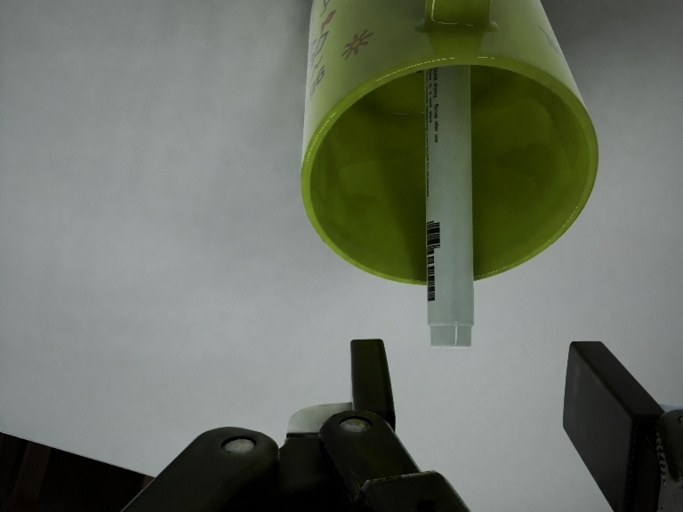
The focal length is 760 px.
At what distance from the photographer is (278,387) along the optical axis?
1.491 feet

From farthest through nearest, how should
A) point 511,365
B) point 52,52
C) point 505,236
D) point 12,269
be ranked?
point 511,365
point 12,269
point 52,52
point 505,236

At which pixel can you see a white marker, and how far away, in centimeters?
(444, 244), 23.5 centimeters

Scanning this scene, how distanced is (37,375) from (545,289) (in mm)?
292

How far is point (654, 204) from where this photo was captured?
0.35 m

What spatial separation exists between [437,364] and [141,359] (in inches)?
6.69

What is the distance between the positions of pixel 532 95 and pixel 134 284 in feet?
0.73

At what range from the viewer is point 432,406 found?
0.47m

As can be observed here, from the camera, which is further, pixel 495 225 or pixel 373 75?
pixel 495 225

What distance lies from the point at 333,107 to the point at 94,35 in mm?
135

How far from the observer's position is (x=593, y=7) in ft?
0.93

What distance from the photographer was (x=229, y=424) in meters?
0.48

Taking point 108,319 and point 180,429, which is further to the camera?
point 180,429

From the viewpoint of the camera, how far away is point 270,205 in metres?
0.35

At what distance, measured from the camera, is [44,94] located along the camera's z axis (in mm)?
309

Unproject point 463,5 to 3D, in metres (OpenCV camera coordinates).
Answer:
(0.031, -0.064, 0.196)

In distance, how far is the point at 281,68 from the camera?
301mm

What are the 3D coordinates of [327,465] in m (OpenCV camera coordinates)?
(-0.002, 0.033, 0.119)
